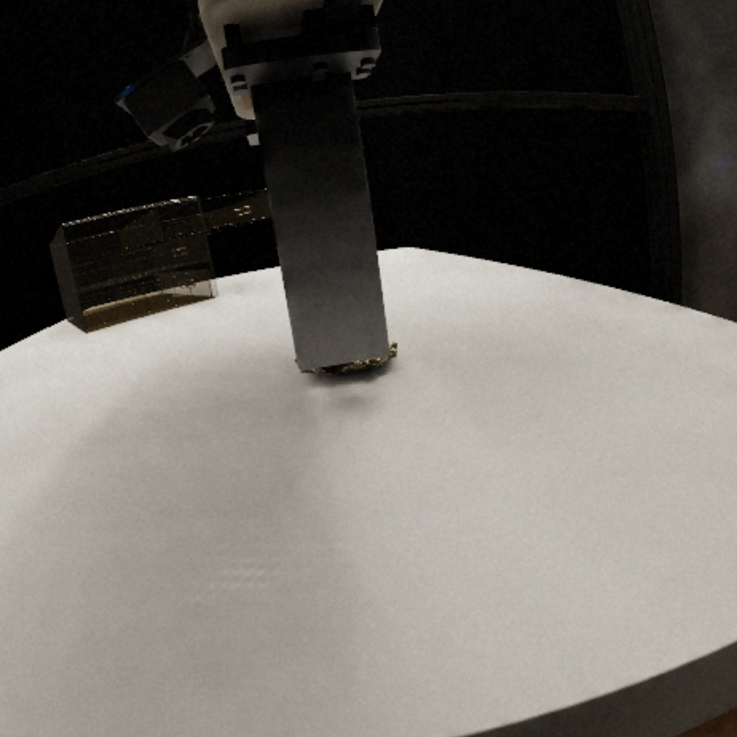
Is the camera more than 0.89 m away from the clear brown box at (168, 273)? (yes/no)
no
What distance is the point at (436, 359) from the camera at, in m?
0.195 m
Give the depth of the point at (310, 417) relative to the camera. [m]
0.154 m
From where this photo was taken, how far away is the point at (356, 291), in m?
0.154 m
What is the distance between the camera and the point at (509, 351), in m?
0.194 m
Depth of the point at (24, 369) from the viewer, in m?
0.331 m
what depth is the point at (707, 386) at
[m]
0.139 m
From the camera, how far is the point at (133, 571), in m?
0.087 m
